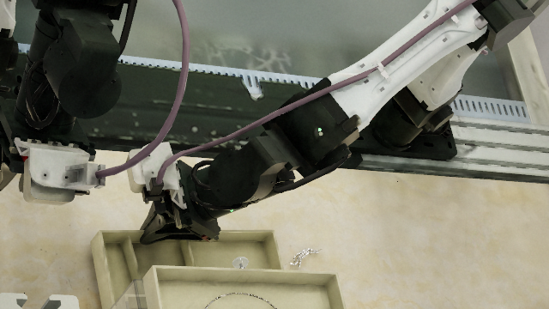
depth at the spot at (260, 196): 161 cm
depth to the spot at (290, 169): 161 cm
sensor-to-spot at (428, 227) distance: 200 cm
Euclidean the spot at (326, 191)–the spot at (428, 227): 15 cm
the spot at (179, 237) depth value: 174 cm
